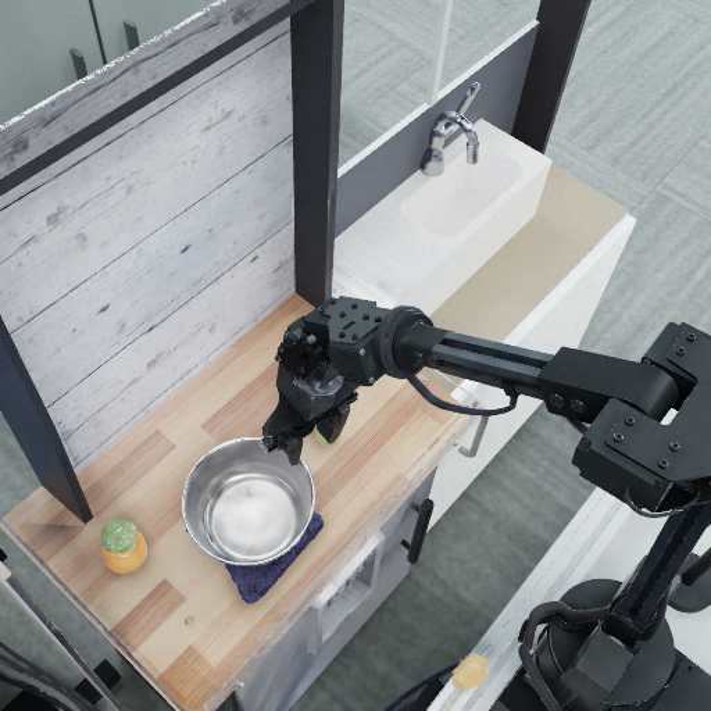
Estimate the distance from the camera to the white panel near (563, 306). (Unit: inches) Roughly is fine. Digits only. 44
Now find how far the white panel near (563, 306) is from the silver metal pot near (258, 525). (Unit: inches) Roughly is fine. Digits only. 21
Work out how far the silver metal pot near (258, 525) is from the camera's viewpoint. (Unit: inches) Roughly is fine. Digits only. 31
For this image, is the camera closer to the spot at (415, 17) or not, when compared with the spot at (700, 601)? No
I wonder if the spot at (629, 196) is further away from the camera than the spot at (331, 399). Yes
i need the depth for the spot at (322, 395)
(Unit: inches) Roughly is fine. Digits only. 26
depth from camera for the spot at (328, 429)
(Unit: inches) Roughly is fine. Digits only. 30
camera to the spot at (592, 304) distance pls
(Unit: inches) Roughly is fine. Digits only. 50
